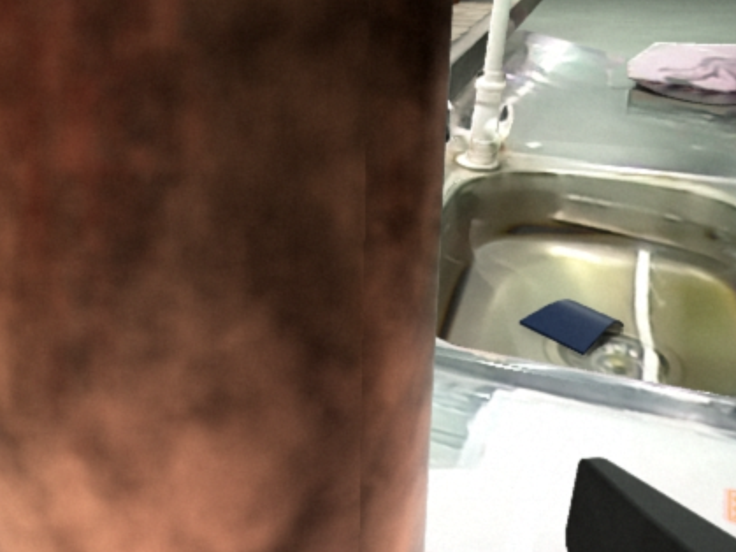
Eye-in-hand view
Now find how far the surface at [32, 290] is from the pale pink rag at [721, 76]. Roughly is fine. Say it as you would aloud. One hundred twenty-eight centimetres
Which is farther out, the pale pink rag at [721, 76] or the white tap at [483, 130]? The pale pink rag
Tell which is farther away: the surface at [148, 9] or the surface at [441, 79]. The surface at [441, 79]
In this image, is the surface at [43, 398] over 6.3 centimetres away from the camera? Reply YES or NO. YES
How far does the surface at [288, 236] sit from the white tap at [483, 130]? Roughly is fine. Say it as you would aloud. Eighty-seven centimetres
